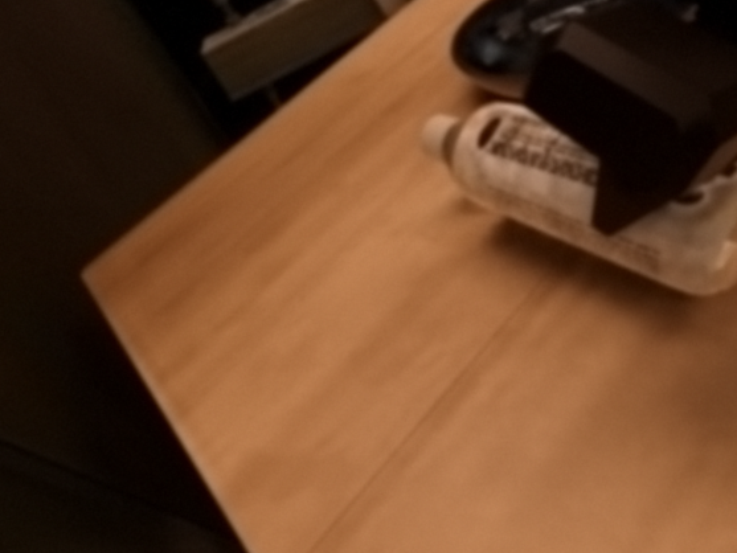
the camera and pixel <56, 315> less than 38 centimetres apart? No.
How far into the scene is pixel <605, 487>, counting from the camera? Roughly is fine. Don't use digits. Twenty-one centimetres.
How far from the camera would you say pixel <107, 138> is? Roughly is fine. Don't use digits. Eighty-five centimetres.
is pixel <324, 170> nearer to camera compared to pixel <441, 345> No.
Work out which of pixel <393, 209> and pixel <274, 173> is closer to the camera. Pixel <393, 209>.
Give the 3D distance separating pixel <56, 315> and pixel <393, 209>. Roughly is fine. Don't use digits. Forty-four centimetres.
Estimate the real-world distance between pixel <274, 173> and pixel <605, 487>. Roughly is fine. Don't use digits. Forty-three centimetres.
